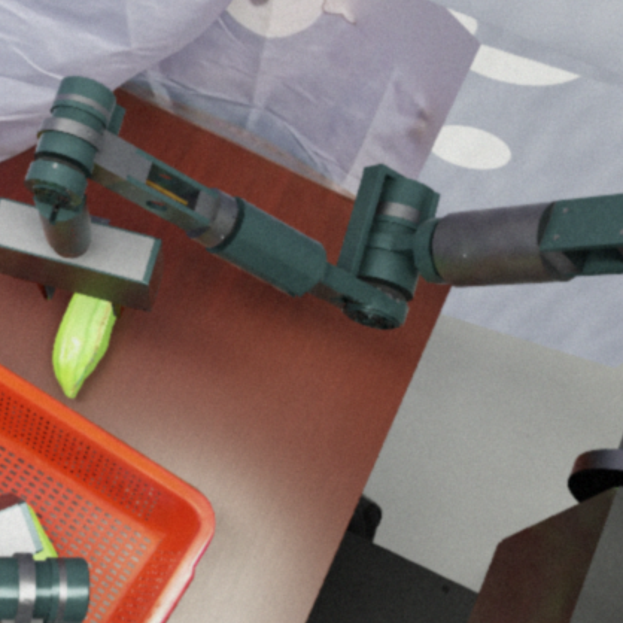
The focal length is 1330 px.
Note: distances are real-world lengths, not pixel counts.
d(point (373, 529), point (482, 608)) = 985mm
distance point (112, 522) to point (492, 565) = 446mm
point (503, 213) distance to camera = 1109mm
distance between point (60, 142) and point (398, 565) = 1044mm
